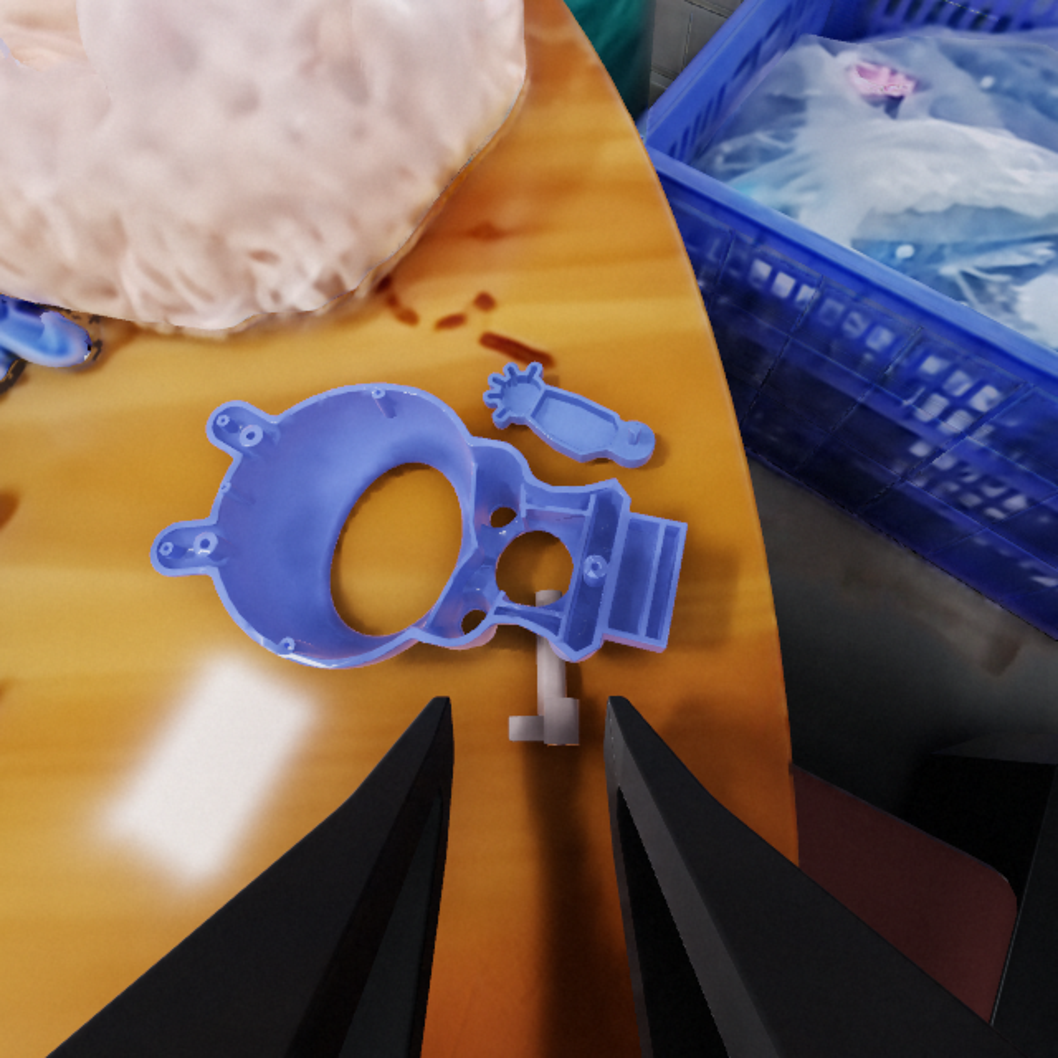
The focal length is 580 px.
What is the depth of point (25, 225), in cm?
13.4
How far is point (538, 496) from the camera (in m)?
0.122
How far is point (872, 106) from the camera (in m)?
0.716
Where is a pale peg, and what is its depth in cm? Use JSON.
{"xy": [549, 686], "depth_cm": 12.3}
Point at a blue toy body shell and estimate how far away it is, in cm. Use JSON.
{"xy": [273, 473], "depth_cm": 13.5}
